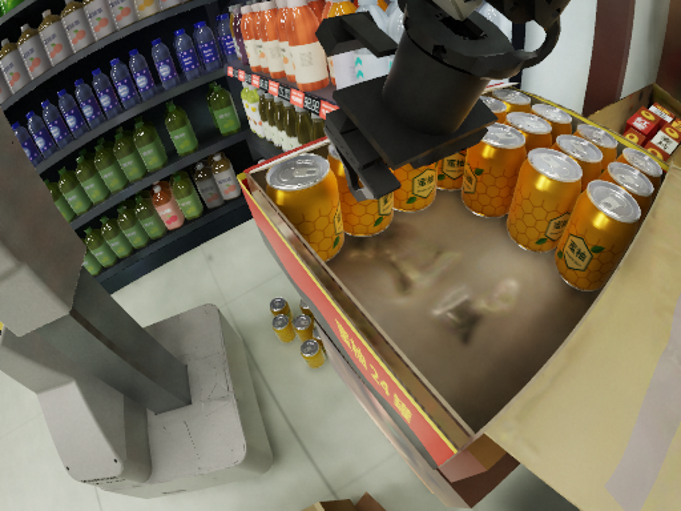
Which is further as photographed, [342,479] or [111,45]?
[111,45]

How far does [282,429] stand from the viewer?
87.9 cm

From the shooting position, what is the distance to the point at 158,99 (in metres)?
1.013

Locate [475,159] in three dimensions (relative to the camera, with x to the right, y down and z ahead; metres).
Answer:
(0.138, -0.099, 0.307)

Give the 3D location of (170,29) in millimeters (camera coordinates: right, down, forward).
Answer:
(-749, -996, 1077)

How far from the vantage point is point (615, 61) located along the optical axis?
329 mm

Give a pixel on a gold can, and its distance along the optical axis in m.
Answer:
(611, 224), 0.204 m

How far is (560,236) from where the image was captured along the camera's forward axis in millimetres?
282

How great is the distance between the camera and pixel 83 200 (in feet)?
3.478

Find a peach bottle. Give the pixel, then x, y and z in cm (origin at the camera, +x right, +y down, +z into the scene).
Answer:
(57, 49), at (-98.3, -71.5, 67.7)

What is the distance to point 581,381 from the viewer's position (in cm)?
11.4

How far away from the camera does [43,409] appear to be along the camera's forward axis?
19.94 inches

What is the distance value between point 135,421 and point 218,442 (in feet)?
0.758

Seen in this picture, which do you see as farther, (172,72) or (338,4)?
(172,72)

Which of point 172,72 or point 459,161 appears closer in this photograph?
point 459,161

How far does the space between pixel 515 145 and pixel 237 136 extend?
4.082 feet

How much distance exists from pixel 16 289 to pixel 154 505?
2.775 ft

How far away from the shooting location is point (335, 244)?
0.315 meters

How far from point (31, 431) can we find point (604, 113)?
2.126 metres

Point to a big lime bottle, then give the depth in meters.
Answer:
(225, 113), 1.217 meters
